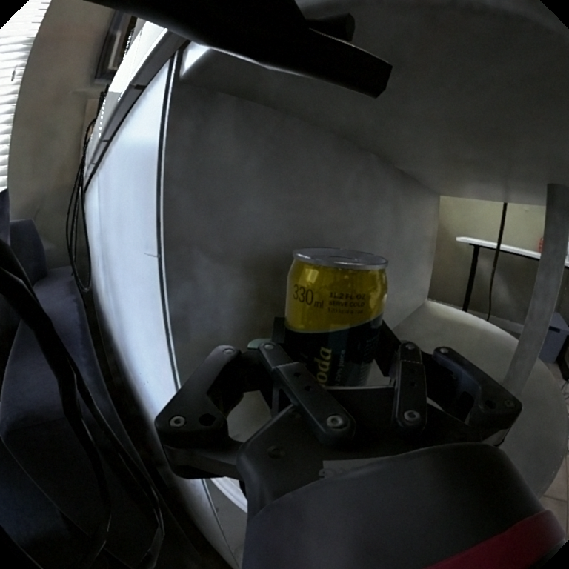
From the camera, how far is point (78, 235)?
2.733ft

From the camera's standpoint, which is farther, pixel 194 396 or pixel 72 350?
pixel 72 350

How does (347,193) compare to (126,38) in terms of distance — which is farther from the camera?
(126,38)

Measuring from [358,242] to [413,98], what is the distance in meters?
0.157

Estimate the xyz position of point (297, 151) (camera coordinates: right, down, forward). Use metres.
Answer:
(0.009, -0.092, 0.166)

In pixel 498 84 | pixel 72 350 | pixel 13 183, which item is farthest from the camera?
pixel 13 183

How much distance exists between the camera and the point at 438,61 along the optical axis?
0.208 ft

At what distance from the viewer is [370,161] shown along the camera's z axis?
0.237m

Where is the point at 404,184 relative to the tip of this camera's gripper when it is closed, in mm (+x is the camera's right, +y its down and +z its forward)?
(134, -166, 142)

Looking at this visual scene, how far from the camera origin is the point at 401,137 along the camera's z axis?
17.0 centimetres

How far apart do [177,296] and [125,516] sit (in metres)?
0.375

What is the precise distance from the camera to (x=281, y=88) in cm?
11.2

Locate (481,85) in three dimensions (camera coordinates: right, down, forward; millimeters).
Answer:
(86, -86, 67)

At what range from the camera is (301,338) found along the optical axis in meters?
0.134

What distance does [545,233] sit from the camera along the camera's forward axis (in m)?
0.172

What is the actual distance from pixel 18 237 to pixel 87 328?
48.4cm

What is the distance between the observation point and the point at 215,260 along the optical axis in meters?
0.142

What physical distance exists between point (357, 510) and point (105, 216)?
14.84 inches

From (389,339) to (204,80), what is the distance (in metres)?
0.167

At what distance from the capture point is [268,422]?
0.078 metres

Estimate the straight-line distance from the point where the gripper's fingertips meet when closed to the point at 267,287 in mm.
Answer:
49

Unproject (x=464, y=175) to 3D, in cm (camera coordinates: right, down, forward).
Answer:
(21.6, -13.1, 24.5)

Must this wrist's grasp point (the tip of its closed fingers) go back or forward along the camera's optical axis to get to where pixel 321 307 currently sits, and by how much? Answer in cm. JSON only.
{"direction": "back", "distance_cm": 4.7}

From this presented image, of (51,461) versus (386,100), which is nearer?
(386,100)

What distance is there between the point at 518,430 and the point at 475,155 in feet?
0.851

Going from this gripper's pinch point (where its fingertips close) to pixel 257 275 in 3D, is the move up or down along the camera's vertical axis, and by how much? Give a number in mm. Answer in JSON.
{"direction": "up", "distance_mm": 36}

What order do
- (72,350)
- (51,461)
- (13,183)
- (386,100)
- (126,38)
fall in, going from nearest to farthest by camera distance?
(386,100) < (51,461) < (72,350) < (13,183) < (126,38)
